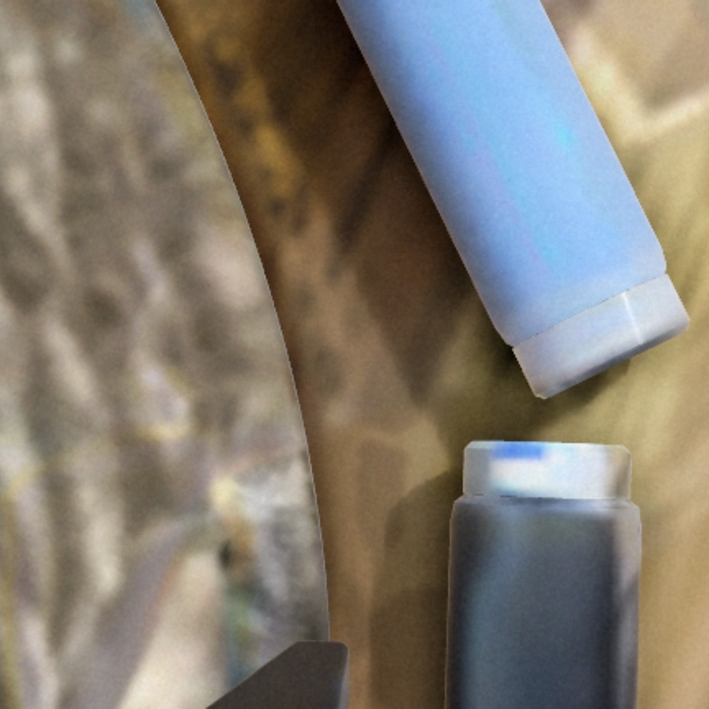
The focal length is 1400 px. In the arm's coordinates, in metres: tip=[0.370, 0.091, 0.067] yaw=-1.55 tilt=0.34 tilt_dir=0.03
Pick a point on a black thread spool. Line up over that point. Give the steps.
Black thread spool: at (578, 535)
Spot straight below the gripper: (543, 693)
Offset right in the picture ≈ 0.003 m
Offset up in the picture ≈ 0.014 m
Picture right, in the arm's axes = (cos(yaw), sin(yaw)) = (cos(-1.55), sin(-1.55)) = (0.021, -1.000)
Picture up, in the arm's axes = (-sin(yaw), cos(yaw)) = (1.000, 0.021)
Move = offset right × picture right + offset up × picture up = 0.003 × (0.021, -1.000) + 0.014 × (1.000, 0.021) = (0.014, -0.003) m
Goal = tip + move = (0.370, 0.091) + (0.014, -0.003) = (0.384, 0.088) m
Length of the move = √(0.014² + (-0.003)²) = 0.014 m
Lined up before the move (within 0.02 m)? 0.014 < 0.02, so yes
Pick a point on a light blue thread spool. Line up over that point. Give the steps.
Light blue thread spool: at (521, 197)
Spot straight below the gripper: (543, 693)
Offset right in the picture ≈ -0.003 m
Offset up in the picture ≈ 0.042 m
Picture right, in the arm's axes = (cos(yaw), sin(yaw)) = (cos(-1.55), sin(-1.55)) = (0.021, -1.000)
Picture up, in the arm's axes = (-sin(yaw), cos(yaw)) = (1.000, 0.021)
Move = offset right × picture right + offset up × picture up = -0.003 × (0.021, -1.000) + 0.042 × (1.000, 0.021) = (0.042, 0.004) m
Goal = tip + move = (0.370, 0.091) + (0.042, 0.004) = (0.412, 0.095) m
Length of the move = √(0.042² + 0.004²) = 0.042 m
Lined up before the move (within 0.02 m)? 0.042 ≥ 0.02, so no
